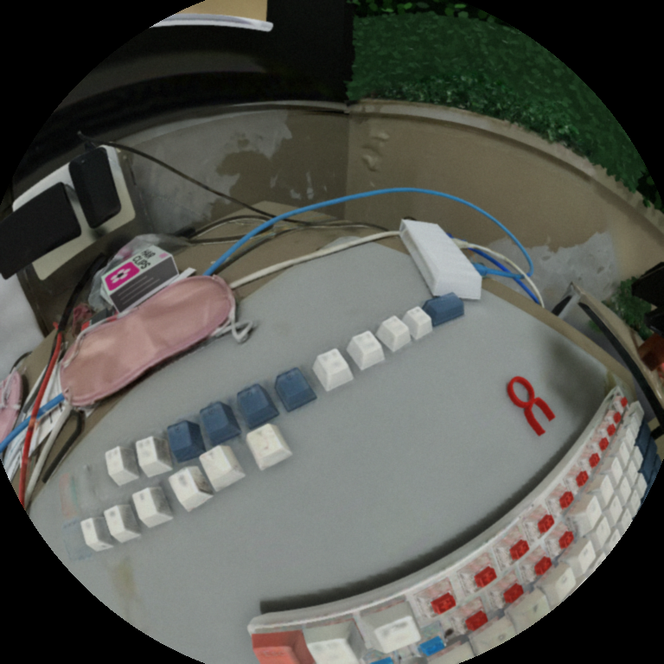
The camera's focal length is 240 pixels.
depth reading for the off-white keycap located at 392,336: 0.149 m
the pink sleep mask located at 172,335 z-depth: 0.142 m
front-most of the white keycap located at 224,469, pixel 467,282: the white keycap located at 224,469
